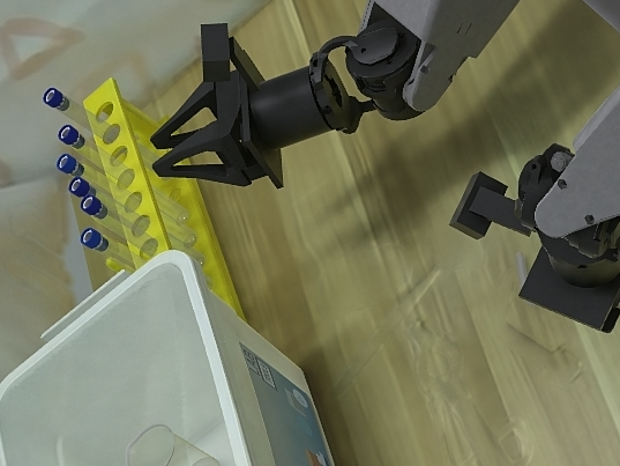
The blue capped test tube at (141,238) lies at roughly 244 cm from the camera.
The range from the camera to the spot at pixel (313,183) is 250 cm.
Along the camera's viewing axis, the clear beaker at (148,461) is 239 cm out.
